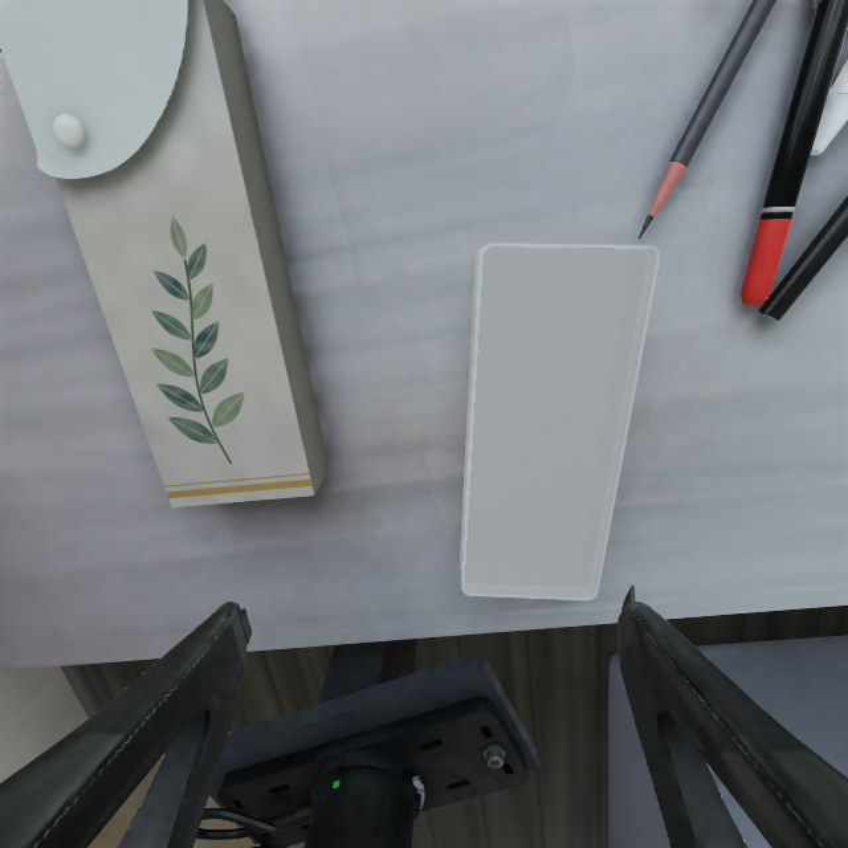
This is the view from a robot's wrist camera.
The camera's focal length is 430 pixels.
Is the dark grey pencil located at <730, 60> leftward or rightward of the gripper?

right

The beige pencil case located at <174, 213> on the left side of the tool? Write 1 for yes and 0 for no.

1

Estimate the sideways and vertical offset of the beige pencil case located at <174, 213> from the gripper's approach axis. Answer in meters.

0.099 m to the left, then 0.075 m up

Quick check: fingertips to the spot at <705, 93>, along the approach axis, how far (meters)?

about 0.144 m

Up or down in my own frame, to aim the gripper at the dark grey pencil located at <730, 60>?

up

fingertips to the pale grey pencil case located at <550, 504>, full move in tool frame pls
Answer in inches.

2.1 in to the right, then 1.8 in down, then 3.7 in forward

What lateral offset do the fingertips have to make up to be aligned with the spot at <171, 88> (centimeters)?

9.0 cm to the left

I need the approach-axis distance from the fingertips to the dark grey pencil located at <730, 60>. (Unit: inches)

about 5.6 in

